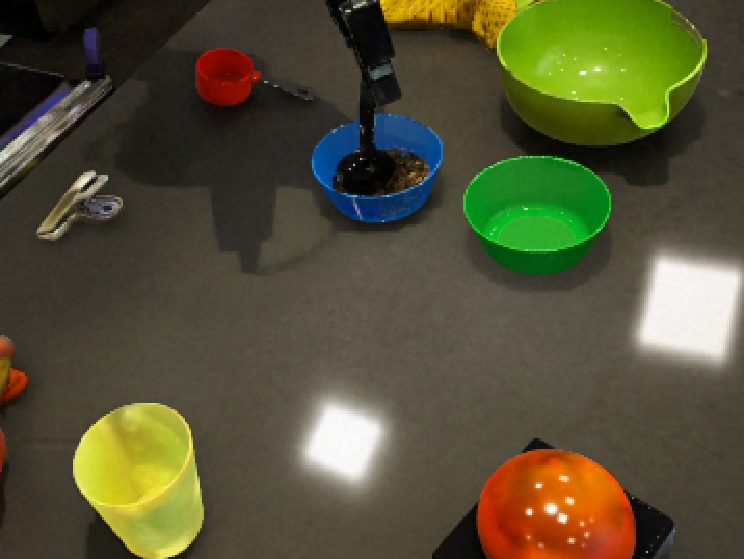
### Could a parallel gripper set to 20 centimetres close around the yellow cup near column 113, row 468?
(1) Yes
(2) No
(1) Yes

### What's the as-the-crow-flies distance from the blue bowl near column 377, row 206 to the yellow cup near column 113, row 468?
(1) 215 centimetres
(2) 60 centimetres
(3) 113 centimetres
(4) 32 centimetres
(4) 32 centimetres

### Measure the yellow cup near column 113, row 468 for me, longest side.
(1) 5 centimetres
(2) 10 centimetres
(2) 10 centimetres

### Give me the range from the camera to the clip.
(1) 50 centimetres
(2) 92 centimetres
(2) 92 centimetres

